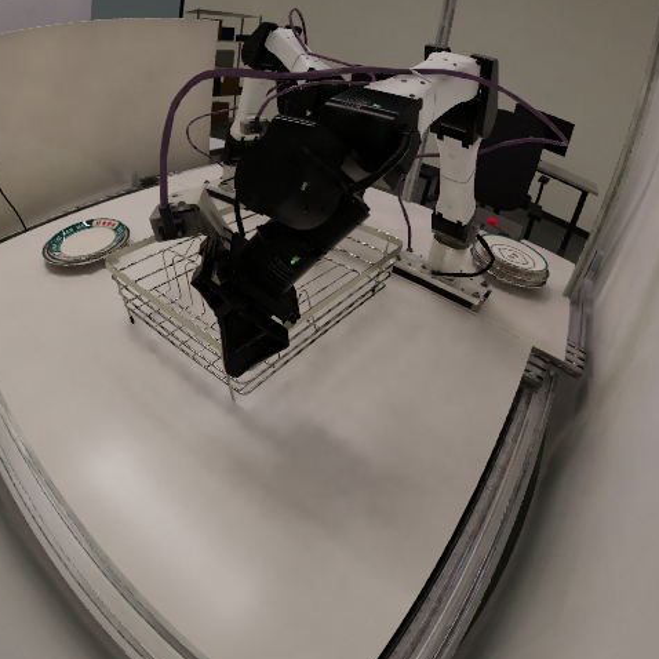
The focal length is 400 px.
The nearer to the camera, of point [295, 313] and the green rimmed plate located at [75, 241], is point [295, 313].
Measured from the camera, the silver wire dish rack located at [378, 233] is 693 mm away.
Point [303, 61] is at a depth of 640 mm.
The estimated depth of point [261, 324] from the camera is 336 mm.
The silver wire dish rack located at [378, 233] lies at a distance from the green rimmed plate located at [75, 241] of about 649 mm.
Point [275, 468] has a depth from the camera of 422 mm.
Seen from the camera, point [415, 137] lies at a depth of 289 mm.
